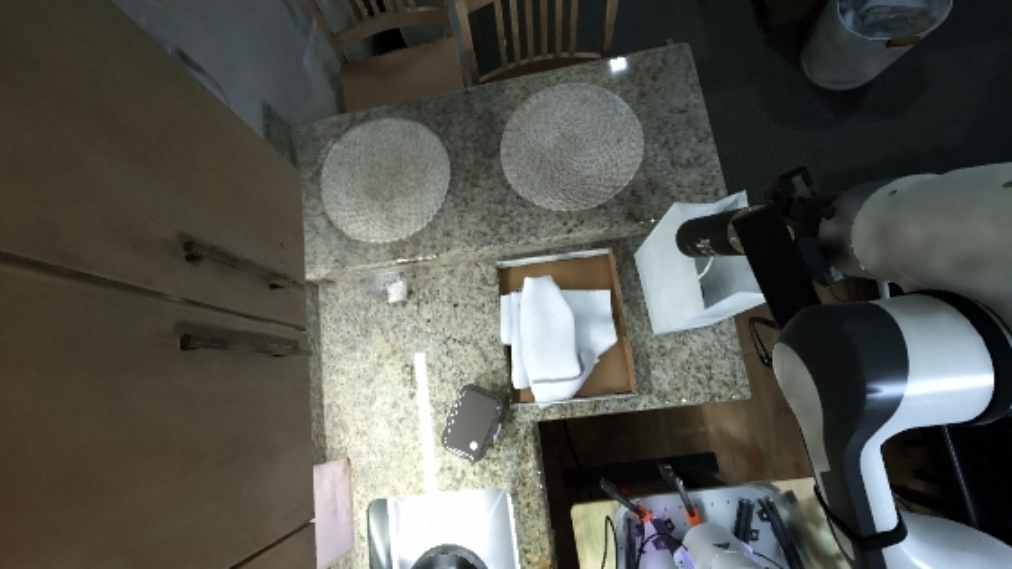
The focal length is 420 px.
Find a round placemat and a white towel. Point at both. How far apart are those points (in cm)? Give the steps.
Round placemat: at (362, 198), depth ≈ 119.1 cm
White towel: at (555, 316), depth ≈ 109.7 cm
Difference across the image ≈ 63.1 cm
Depth difference = 119.1 − 109.7 = 9.4 cm
Total distance = √(difference across the image² + depth difference²) = √(63.1² + 9.4²) = 63.8 cm
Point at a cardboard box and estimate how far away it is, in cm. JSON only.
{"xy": [620, 375], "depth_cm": 112.2}
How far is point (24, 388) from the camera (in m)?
0.282
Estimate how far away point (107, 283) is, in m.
0.359
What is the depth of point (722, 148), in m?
2.054
